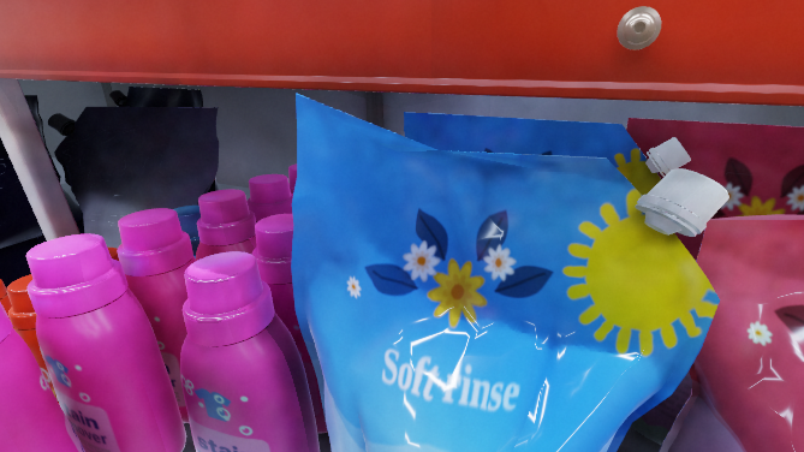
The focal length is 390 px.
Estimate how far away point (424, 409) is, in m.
0.157
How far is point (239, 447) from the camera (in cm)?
24.8
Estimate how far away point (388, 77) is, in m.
0.135
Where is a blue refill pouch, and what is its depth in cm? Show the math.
Position in the image: (587, 320)
Edge pixels: (294, 301), (684, 376)
Size in pixels = √((684 − 294)² + (376 − 301)²) = 397 px
True size ≈ 17.4 cm
Depth = focal length × true size / size in pixels = 390 × 17.4 / 397 = 17.1 cm
